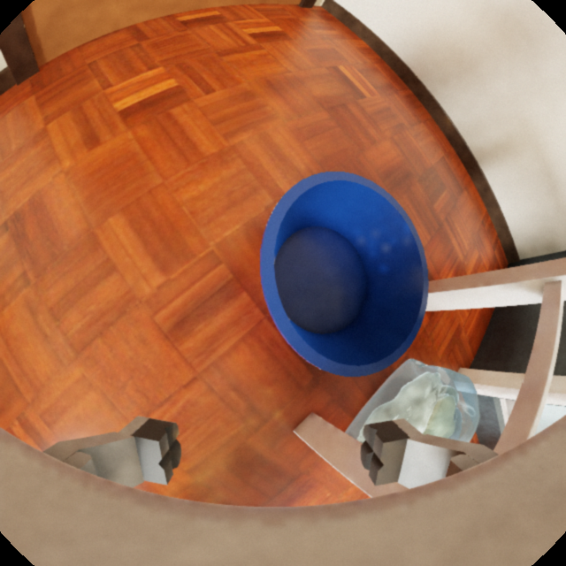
Measure the sideways offset of the basin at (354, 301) from the jaws. In cm, please.
right by 14.0
How far does the TCP still need to travel forward to reach the level of the spot at (299, 391)? In cm, please. Digits only.
30.4
What do the fingertips have to move, sideways, up/down and forward/back, to reach the spot at (332, 242)? In cm, please.
right by 10.1, up by 14.7, forward by 33.0
how far is the basin in front of gripper along the direction its pointing
In cm, please. Digits only.
33.8
distance left right from fingers to the spot at (205, 408)? In cm, please.
left by 9.2
To have my jaws aim straight at the basin, which way in my camera view: up or down?
up
How far must the jaws travel forward to reach the level of the spot at (205, 408)? In cm, please. Digits only.
25.7
